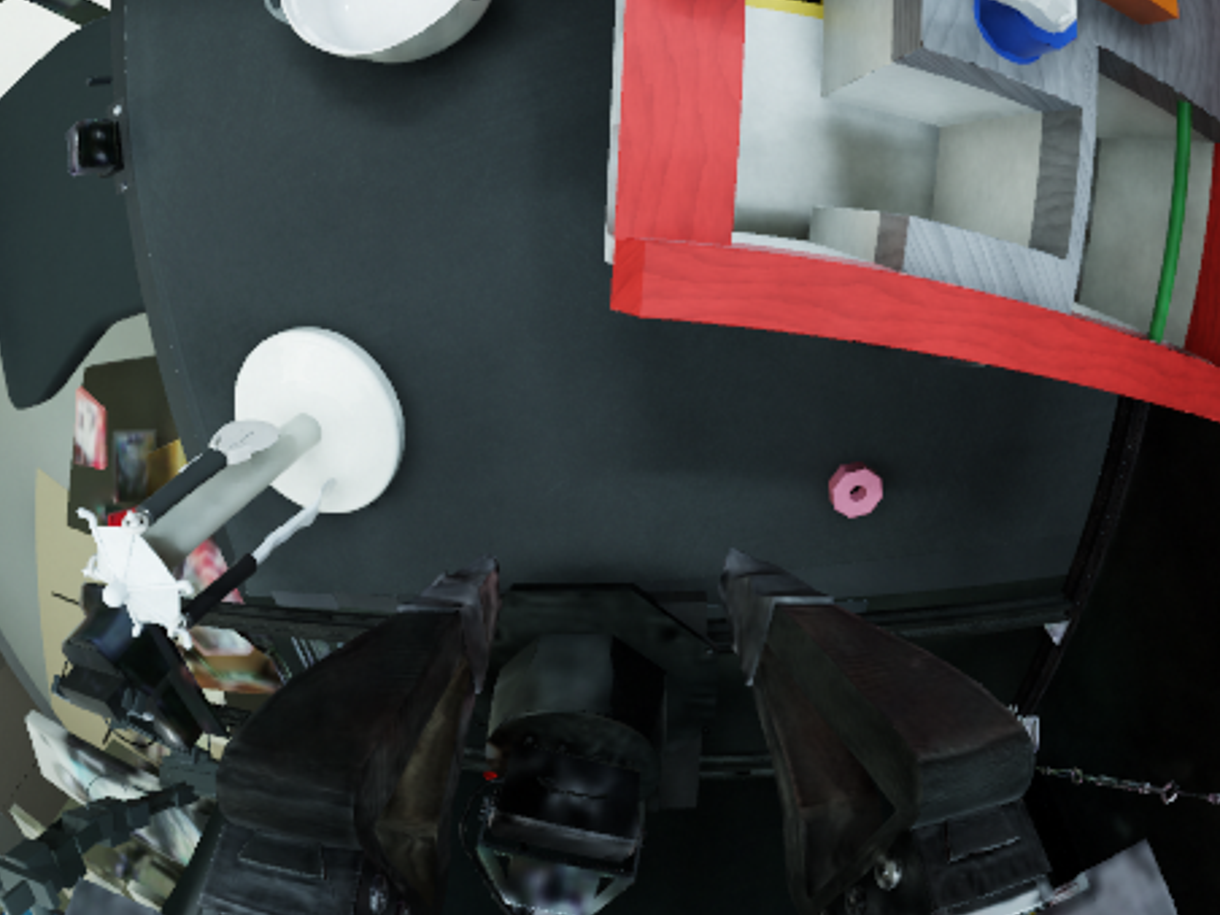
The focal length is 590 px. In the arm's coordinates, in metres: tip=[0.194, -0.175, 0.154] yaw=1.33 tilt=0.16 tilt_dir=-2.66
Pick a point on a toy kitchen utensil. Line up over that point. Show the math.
Toy kitchen utensil: at (252, 438)
Going straight down, the gripper lands at: (633, 332)
Gap right in the picture: about -0.200 m
Gap up in the picture: about -0.033 m
Picture right, in the arm's axes = (cos(yaw), sin(yaw)) = (cos(1.33), sin(1.33)) = (0.238, 0.971)
Picture up, in the arm's axes = (-sin(yaw), cos(yaw)) = (-0.971, 0.238)
Move = gap right * picture right + gap up * picture up = -0.200 * (0.238, 0.971) + (-0.033) * (-0.971, 0.238) = (-0.016, -0.202) m
Goal = tip + move = (0.194, -0.175) + (-0.016, -0.202) = (0.178, -0.377) m
Length of the move = sqrt((-0.016)^2 + (-0.202)^2) = 0.203 m
Lined up to begin with (within 0.02 m)? 0.203 >= 0.02, so no
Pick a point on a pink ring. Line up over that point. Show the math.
Pink ring: at (865, 497)
Going straight down, the gripper lands at: (633, 332)
Gap right in the picture: about 0.158 m
Gap up in the picture: about -0.095 m
Picture right, in the arm's axes = (cos(yaw), sin(yaw)) = (cos(1.33), sin(1.33)) = (0.238, 0.971)
Picture up, in the arm's axes = (-sin(yaw), cos(yaw)) = (-0.971, 0.238)
Move = gap right * picture right + gap up * picture up = 0.158 * (0.238, 0.971) + (-0.095) * (-0.971, 0.238) = (0.130, 0.131) m
Goal = tip + move = (0.194, -0.175) + (0.130, 0.131) = (0.324, -0.044) m
Length of the move = sqrt(0.130^2 + 0.131^2) = 0.185 m
Lined up to begin with (within 0.02 m)? 0.185 >= 0.02, so no
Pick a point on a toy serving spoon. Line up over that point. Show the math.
Toy serving spoon: at (246, 568)
Going straight down, the gripper lands at: (633, 332)
Gap right in the picture: about -0.197 m
Gap up in the picture: about -0.092 m
Picture right, in the arm's axes = (cos(yaw), sin(yaw)) = (cos(1.33), sin(1.33)) = (0.238, 0.971)
Picture up, in the arm's axes = (-sin(yaw), cos(yaw)) = (-0.971, 0.238)
Move = gap right * picture right + gap up * picture up = -0.197 * (0.238, 0.971) + (-0.092) * (-0.971, 0.238) = (0.042, -0.213) m
Goal = tip + move = (0.194, -0.175) + (0.042, -0.213) = (0.236, -0.388) m
Length of the move = sqrt(0.042^2 + (-0.213)^2) = 0.217 m
Lined up to begin with (within 0.02 m)? 0.217 >= 0.02, so no
